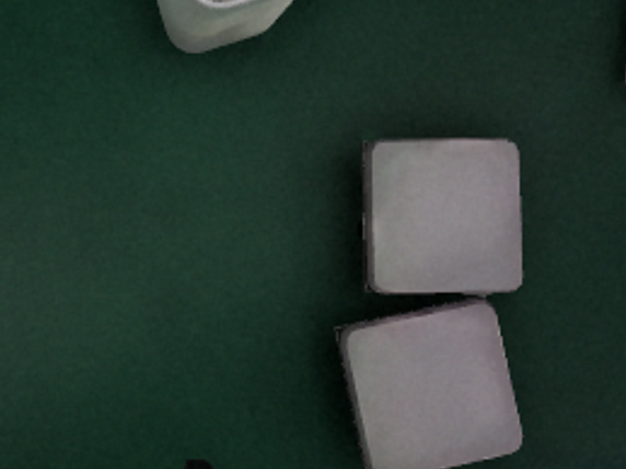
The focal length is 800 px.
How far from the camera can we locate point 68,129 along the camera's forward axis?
0.636 feet

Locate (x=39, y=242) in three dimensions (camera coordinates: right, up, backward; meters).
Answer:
(-0.069, -0.002, -0.192)

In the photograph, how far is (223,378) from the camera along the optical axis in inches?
8.07

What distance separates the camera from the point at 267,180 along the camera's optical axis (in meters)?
0.21

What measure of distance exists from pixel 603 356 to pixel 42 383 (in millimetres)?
144

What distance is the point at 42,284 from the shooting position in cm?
19.2

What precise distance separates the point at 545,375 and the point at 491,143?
0.212ft

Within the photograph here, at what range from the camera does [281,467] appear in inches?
8.23

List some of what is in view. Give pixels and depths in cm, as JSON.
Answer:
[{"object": "white square block", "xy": [431, 383], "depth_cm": 19.8}]

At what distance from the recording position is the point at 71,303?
0.19 metres

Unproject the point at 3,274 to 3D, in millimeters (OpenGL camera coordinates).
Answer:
(-78, -10, -189)

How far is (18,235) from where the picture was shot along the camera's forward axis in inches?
7.49

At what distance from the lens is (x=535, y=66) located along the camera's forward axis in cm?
22.8
